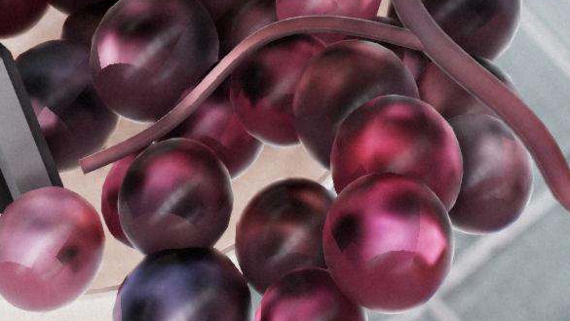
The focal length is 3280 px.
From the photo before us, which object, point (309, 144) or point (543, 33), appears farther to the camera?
point (543, 33)

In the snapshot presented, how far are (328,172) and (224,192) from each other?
5.8 cm

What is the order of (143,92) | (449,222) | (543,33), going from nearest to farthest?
(449,222), (143,92), (543,33)

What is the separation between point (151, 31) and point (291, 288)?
5.2 cm

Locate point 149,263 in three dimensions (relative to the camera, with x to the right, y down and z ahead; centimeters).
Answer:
(-1.8, 1.4, 44.6)

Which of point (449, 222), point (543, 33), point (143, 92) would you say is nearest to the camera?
point (449, 222)

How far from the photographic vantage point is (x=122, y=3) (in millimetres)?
476

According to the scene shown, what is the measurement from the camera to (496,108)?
17.36 inches

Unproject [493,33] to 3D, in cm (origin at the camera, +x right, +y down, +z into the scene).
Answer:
(3.0, -1.8, 47.5)

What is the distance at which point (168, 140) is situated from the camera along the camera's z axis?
0.45 metres

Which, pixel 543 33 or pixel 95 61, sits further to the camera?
pixel 543 33

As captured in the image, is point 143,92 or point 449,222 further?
point 143,92

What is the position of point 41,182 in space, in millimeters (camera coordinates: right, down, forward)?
(-35, 3, 473)

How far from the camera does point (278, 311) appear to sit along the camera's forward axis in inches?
17.17

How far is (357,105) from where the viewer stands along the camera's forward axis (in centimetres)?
44.9

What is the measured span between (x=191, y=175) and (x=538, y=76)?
0.14 meters

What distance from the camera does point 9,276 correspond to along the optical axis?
0.46m

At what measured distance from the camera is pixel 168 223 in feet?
1.46

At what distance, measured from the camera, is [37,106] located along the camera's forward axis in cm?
48.1

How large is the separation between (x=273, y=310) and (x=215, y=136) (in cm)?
4.1

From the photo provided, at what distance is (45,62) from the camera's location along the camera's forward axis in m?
0.48

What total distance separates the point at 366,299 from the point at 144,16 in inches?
2.53

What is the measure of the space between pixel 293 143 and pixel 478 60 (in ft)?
0.09
